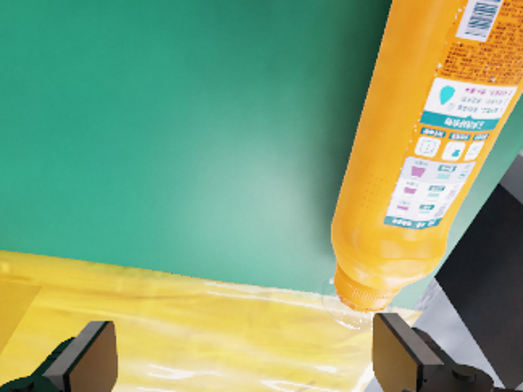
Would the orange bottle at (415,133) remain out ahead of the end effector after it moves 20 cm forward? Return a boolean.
false
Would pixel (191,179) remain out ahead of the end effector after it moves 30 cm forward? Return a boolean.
false
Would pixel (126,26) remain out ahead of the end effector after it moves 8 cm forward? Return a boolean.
true
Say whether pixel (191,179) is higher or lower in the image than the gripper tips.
higher
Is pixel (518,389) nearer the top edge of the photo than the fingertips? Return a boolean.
false
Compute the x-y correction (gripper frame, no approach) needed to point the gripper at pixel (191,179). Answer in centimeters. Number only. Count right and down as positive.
[-4.1, -3.8]
